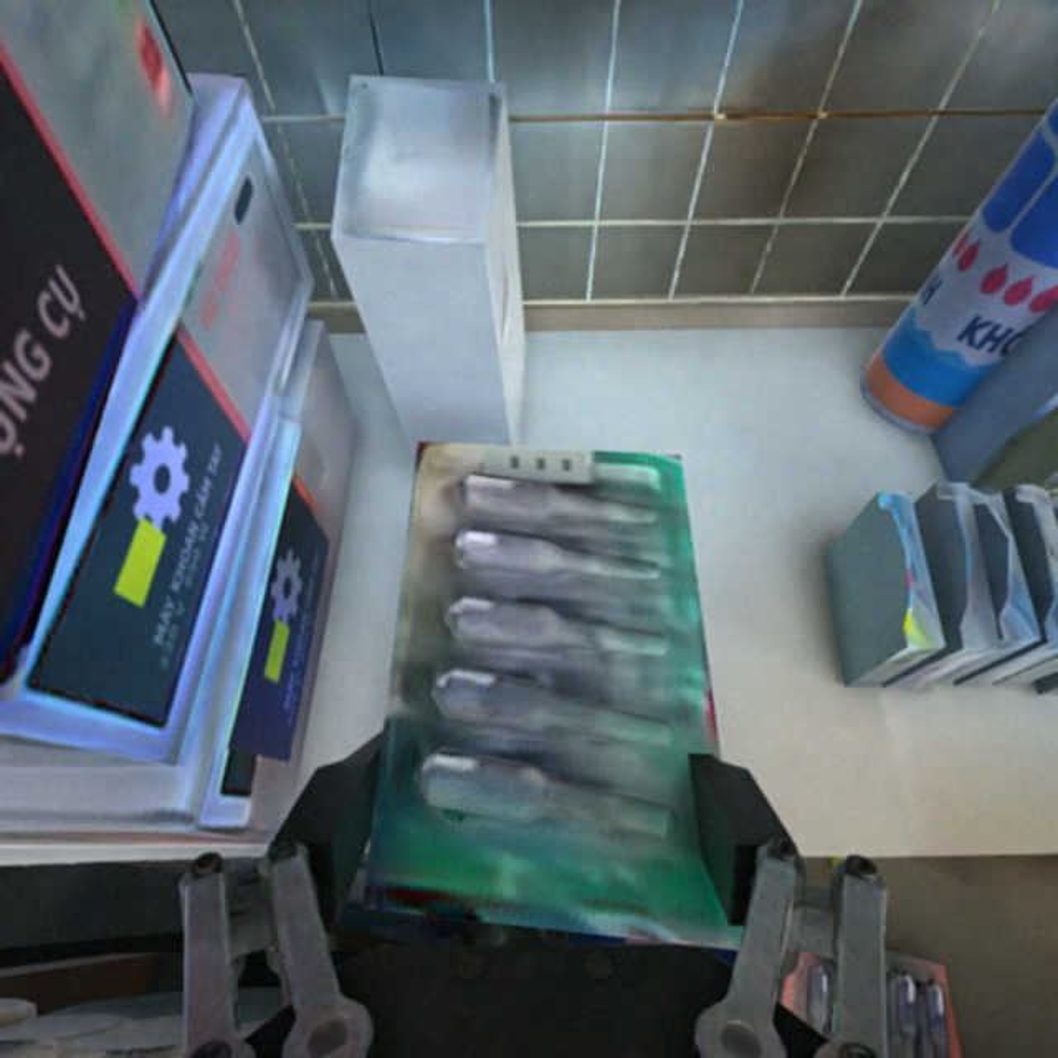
The green blister card at (554, 579): how long? Answer in a sentence.
I'd say 142 mm.

how wide would u say the green blister card at (554, 579) is
Answer in a sentence.
It's about 94 mm across.

Depth of the green blister card at (554, 579) from the viewer? Answer in a sentence.
That's 178 mm.

How far from the camera would you say the dark grey packet at (903, 635) is? Tell me briefly.
Somewhere near 210 mm.

